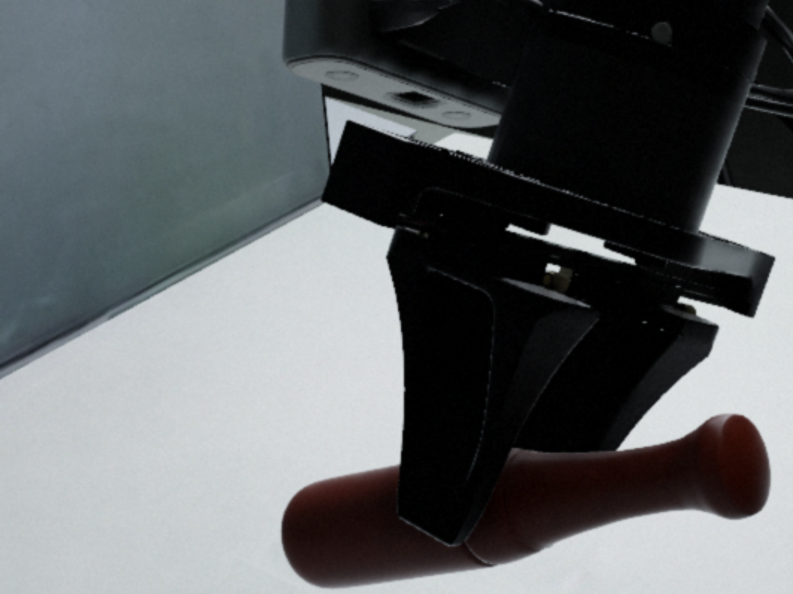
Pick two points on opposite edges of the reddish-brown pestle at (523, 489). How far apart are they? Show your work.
True span ≈ 2.7 cm
Edge pixels: (517, 448), (533, 553)
Apparent span = sqrt((533 - 517)^2 + (553 - 448)^2) = 106 px
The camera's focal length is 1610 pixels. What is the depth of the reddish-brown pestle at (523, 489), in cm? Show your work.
Depth = focal length * true span / apparent span = 1610 * 2.7 / 106 = 41.0 cm
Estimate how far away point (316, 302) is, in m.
0.872
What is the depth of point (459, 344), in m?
0.402
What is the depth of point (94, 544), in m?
0.682
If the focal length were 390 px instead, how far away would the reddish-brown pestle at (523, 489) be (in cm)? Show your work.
Depth = focal length * true span / apparent span = 390 * 2.7 / 106 = 9.9 cm
